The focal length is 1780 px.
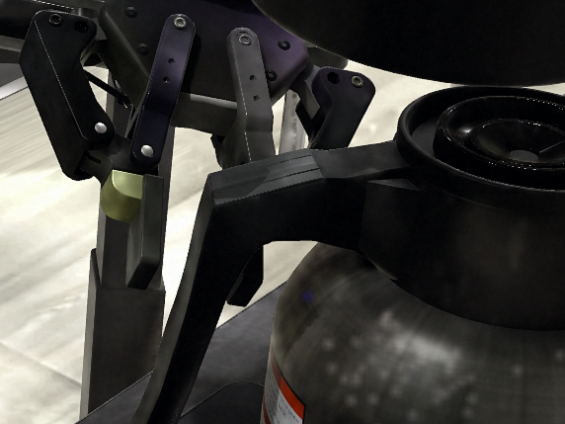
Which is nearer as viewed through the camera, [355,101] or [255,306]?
[355,101]

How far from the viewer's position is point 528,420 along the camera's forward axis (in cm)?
59.2

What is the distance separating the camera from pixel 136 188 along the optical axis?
63.7cm

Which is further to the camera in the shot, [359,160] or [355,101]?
[355,101]

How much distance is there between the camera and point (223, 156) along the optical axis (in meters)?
0.68

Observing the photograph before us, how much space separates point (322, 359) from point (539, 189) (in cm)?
9.8

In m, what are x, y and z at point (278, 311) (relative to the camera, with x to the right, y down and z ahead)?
(-0.002, 0.037, 0.659)

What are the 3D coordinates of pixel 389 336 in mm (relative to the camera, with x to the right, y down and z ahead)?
(37, 42, 608)

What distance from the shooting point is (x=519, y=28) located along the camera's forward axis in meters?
0.47

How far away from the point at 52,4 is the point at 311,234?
8.23 inches

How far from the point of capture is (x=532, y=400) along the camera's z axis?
0.59 m

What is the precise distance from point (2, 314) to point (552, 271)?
1828 millimetres

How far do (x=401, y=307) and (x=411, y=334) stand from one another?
1.2 cm

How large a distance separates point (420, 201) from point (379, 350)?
0.05 metres

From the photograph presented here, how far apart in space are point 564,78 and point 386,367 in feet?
0.50

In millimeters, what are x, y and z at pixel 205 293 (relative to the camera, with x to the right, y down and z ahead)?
(-26, 28, 615)

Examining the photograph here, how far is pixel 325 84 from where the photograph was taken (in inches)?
26.90

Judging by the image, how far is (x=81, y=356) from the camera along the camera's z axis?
229.4cm

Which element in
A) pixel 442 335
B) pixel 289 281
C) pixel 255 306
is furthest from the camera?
pixel 255 306

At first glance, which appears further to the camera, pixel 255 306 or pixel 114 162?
pixel 255 306

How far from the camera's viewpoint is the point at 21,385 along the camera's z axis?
2221mm

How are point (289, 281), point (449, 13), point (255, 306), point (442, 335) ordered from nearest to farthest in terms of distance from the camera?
point (449, 13) → point (442, 335) → point (289, 281) → point (255, 306)

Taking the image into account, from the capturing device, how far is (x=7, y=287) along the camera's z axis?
2.42m
